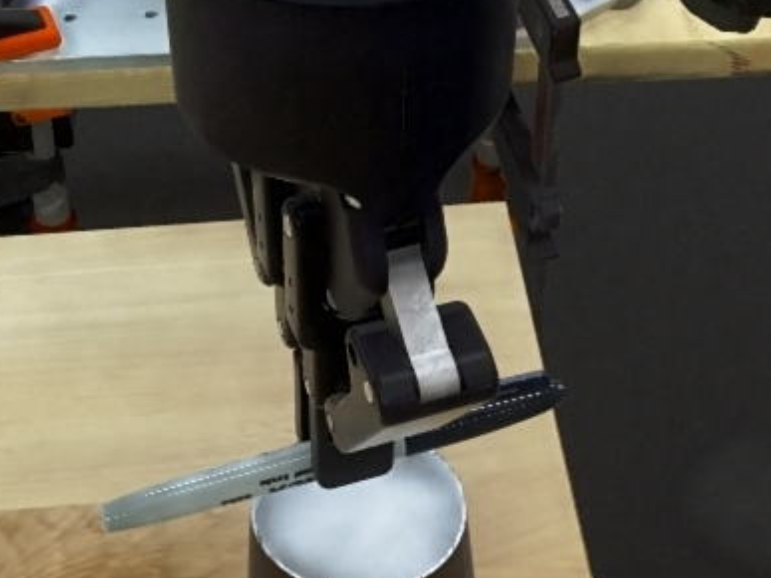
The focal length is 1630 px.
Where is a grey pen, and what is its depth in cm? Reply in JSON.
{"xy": [156, 499], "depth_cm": 43.8}
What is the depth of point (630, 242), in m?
1.986
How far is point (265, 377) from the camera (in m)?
0.643
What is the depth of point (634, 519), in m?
1.689
